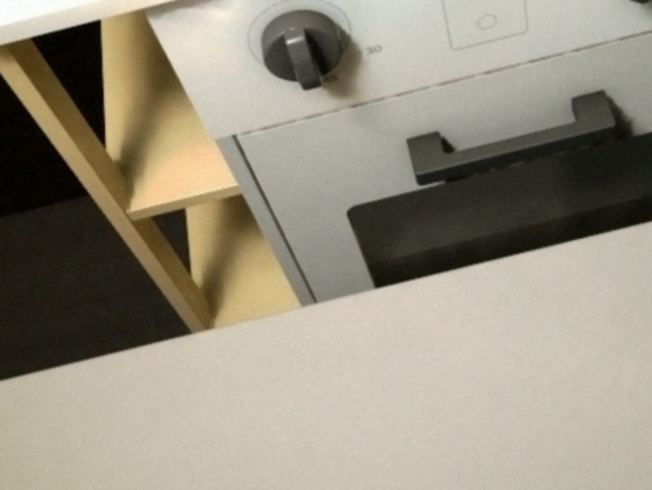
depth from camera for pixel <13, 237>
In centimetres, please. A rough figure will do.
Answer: 116
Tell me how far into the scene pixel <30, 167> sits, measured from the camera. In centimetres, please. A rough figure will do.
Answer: 120
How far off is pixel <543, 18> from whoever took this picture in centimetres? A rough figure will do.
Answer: 56
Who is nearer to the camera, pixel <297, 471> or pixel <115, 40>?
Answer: pixel <297, 471>
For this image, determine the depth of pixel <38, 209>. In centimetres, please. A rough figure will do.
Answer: 117
